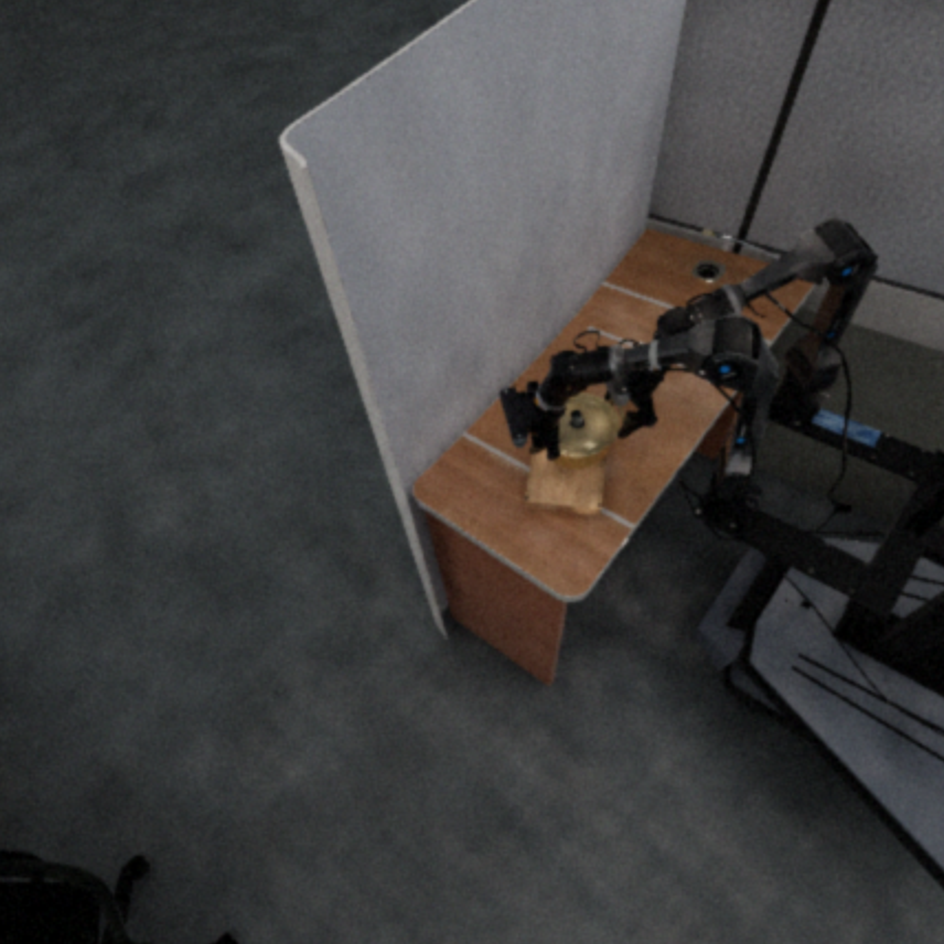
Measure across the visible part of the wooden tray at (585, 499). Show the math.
True span ~ 15.4 cm
Opposite edges: (529, 477), (603, 485)
Apparent span = sqrt((603 - 529)**2 + (485 - 477)**2) = 74 px
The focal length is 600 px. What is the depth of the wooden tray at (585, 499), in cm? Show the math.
Depth = focal length * true span / apparent span = 600 * 15.4 / 74 = 124.9 cm
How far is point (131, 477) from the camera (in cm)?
250.0
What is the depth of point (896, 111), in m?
1.18
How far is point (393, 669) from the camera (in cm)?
192.9
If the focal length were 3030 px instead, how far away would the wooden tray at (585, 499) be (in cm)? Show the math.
Depth = focal length * true span / apparent span = 3030 * 15.4 / 74 = 630.6 cm
